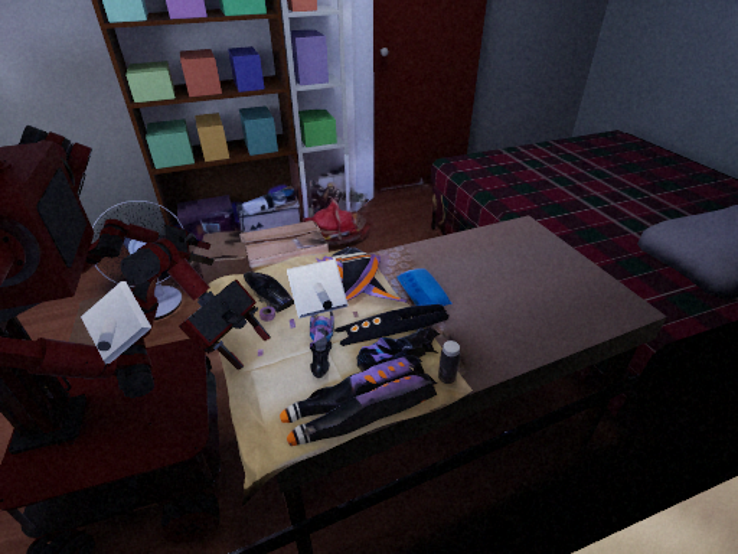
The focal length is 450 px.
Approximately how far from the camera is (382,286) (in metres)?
1.39

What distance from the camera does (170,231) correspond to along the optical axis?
1.47m

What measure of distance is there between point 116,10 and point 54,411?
1.72 m

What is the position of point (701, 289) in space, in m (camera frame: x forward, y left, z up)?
(1.760, -1.314, -0.048)

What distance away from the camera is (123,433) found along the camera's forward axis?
4.670ft

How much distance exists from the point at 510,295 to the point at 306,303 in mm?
844

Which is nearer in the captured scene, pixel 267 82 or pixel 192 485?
pixel 192 485

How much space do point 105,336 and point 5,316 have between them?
796 mm

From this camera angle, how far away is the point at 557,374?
3.949ft

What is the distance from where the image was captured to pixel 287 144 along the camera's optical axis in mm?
2695

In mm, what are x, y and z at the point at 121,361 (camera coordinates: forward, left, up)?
(1034, 575, -196)

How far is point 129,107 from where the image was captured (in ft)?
7.29

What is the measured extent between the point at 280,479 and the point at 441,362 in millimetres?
441

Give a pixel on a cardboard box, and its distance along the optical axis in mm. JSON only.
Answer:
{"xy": [312, 243], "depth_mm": 1545}

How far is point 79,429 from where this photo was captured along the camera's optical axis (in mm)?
1436

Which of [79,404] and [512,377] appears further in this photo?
[79,404]

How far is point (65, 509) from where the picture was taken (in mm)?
1412

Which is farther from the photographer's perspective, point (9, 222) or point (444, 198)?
point (444, 198)
